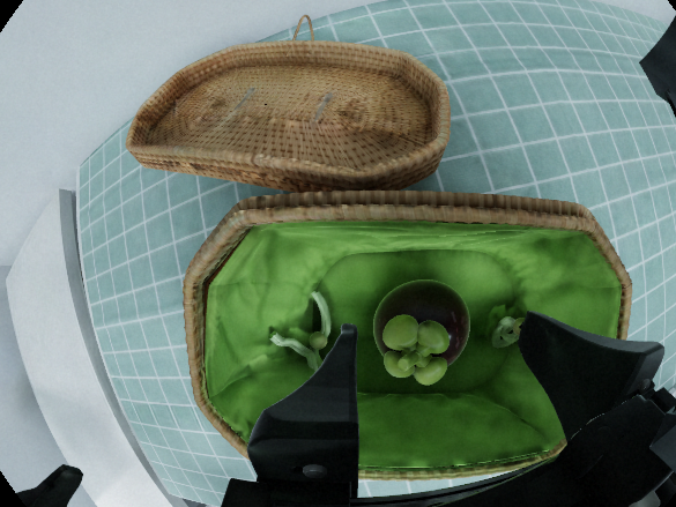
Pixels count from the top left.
Which one is less deep in the scene, the brown wicker basket lid seen at (228, 114) or the dark purple mangosteen fruit seen at (411, 326)?
A: the dark purple mangosteen fruit B: the brown wicker basket lid
A
How much distance separates the camera from the surface at (136, 216)?
A: 13.5 centimeters B: 29.2 centimeters
B
How far is the surface at (102, 399) beyond the surface at (463, 450) as seen from the camera?
A: 20.0 centimeters B: 42.8 centimeters
A
Compute the depth of the surface at (245, 374) in camera coordinates.
A: 17.8 centimeters B: 9.4 centimeters
A
Depth estimate for the surface at (413, 220), please.
A: 7.2 centimeters B: 11.5 centimeters
B
If you measured straight from the surface at (102, 399) to the brown wicker basket lid seen at (228, 114) with a ruler, what would you get?
A: 155.1 centimeters B: 73.0 centimeters C: 106.4 centimeters D: 50.1 centimeters
D
Please tell me the depth of the surface at (170, 261) as seen from the camera.
A: 28.0 centimeters B: 16.0 centimeters C: 9.2 centimeters
A
